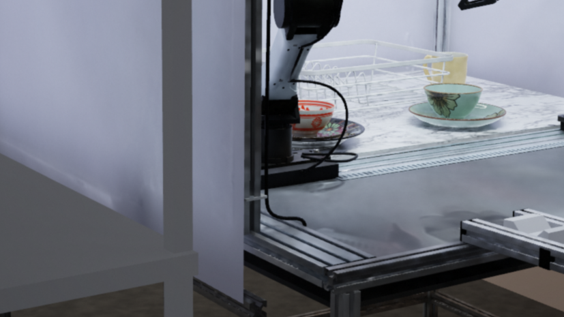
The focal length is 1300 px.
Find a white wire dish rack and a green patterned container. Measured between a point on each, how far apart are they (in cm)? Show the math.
White wire dish rack: pixel (443, 57), depth ~ 277.0 cm
Green patterned container: pixel (444, 105), depth ~ 263.2 cm
Offset in the image plane ~ 10.2 cm
Depth offset = 277.0 - 263.2 = 13.8 cm
Distance = sqrt(offset in the image plane**2 + depth offset**2) = sqrt(10.2**2 + 13.8**2) = 17.2 cm
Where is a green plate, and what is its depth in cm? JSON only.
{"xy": [486, 115], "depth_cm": 270.7}
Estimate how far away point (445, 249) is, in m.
1.825
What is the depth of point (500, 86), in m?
3.124
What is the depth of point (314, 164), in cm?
221.1
